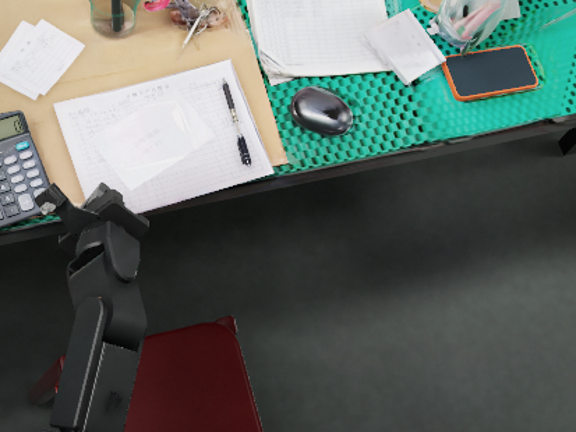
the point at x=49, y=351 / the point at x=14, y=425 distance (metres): 0.16
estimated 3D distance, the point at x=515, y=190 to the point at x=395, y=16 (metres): 0.94
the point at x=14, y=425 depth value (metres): 2.06
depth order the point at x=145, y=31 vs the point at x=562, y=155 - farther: point at x=562, y=155
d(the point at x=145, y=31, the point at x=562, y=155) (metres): 1.30
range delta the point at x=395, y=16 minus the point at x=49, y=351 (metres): -0.50
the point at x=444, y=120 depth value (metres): 1.59
